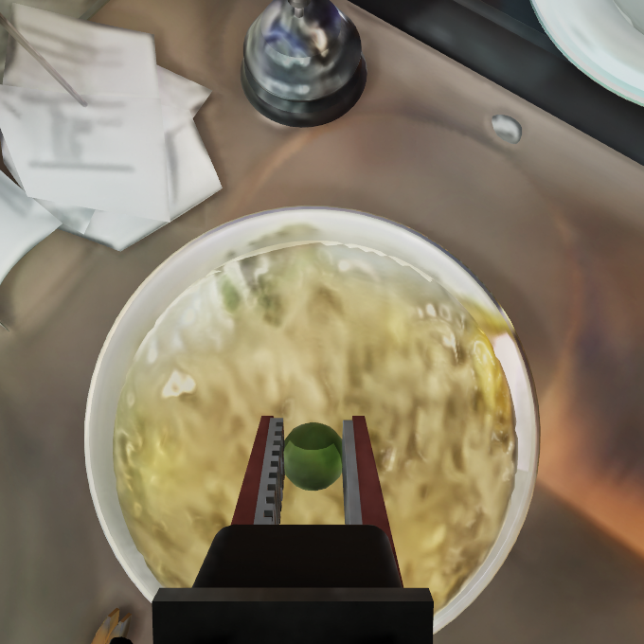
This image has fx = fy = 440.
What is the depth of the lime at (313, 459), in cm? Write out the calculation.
True span ≈ 2.1 cm
Edges: (313, 422), (313, 490)
Apparent span = 490 - 422 = 68 px
Distance from the camera = focal length × true span / apparent span = 440 × 2.1 / 68 = 13.6 cm
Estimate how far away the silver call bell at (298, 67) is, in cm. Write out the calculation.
True span ≈ 7.9 cm
Edges: (258, 111), (347, 16)
Apparent span = √((347 - 258)² + (111 - 16)²) = 130 px
Distance from the camera = focal length × true span / apparent span = 440 × 7.9 / 130 = 26.7 cm
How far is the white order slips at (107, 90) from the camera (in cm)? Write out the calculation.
True span ≈ 10.6 cm
Edges: (2, 131), (165, 68)
Apparent span = √((165 - 2)² + (131 - 68)²) = 175 px
Distance from the camera = focal length × true span / apparent span = 440 × 10.6 / 175 = 26.7 cm
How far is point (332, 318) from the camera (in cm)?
20.0
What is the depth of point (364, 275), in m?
0.213
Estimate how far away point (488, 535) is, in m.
0.194
